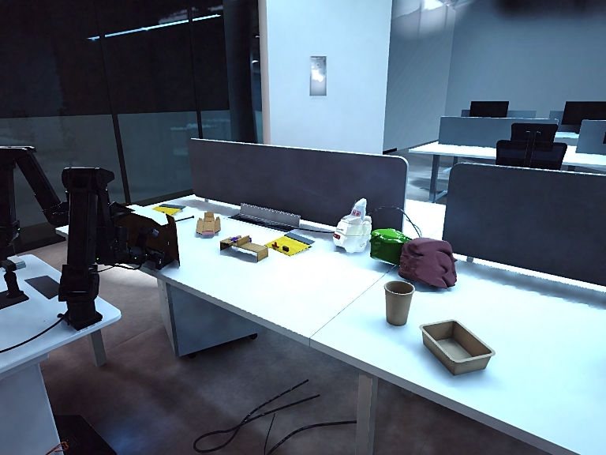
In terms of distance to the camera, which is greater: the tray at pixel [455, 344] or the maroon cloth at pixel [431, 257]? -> maroon cloth
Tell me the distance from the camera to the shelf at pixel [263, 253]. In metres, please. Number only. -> 1.36
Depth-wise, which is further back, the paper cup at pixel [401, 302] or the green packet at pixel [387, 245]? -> green packet
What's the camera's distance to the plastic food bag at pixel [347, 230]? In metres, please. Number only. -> 1.40
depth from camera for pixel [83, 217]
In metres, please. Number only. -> 0.96
